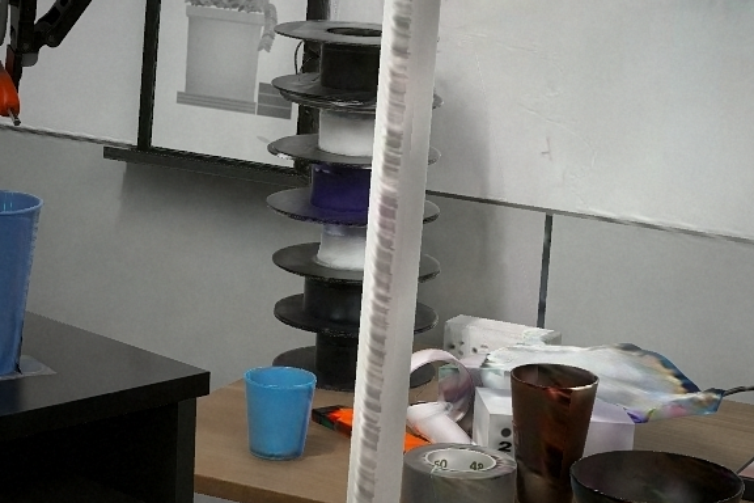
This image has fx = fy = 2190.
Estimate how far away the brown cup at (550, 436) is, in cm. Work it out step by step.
Physical span ≈ 7.4 cm
Opposite edges: (513, 428), (585, 444)
Apparent span = √((585 − 513)² + (444 − 428)²) = 74 px
Depth = focal length × physical span ÷ apparent span = 2190 × 7.4 ÷ 74 = 219.0 cm
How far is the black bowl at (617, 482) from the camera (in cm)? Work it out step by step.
Physical span ≈ 15.8 cm
Opposite edges: (575, 500), (740, 500)
Apparent span = 740 − 575 = 165 px
Depth = focal length × physical span ÷ apparent span = 2190 × 15.8 ÷ 165 = 209.7 cm
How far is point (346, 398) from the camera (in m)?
2.562
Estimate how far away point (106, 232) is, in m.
3.041
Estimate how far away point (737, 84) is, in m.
2.605
